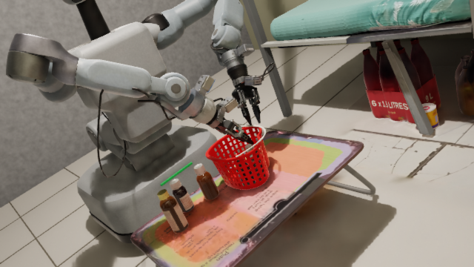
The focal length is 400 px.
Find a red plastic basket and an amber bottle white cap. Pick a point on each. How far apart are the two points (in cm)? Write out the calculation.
Red plastic basket: pixel (222, 162), depth ≈ 120.0 cm
Amber bottle white cap: pixel (211, 194), depth ≈ 124.6 cm
Difference in the image plane ≈ 10.9 cm
Depth difference = 124.6 − 120.0 = 4.6 cm
Distance = √(difference in the image plane² + depth difference²) = √(10.9² + 4.6²) = 11.8 cm
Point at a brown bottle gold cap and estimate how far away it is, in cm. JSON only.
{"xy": [174, 213], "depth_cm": 113.2}
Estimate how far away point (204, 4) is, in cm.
152.8
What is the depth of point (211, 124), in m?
1.156
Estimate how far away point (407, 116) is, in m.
1.698
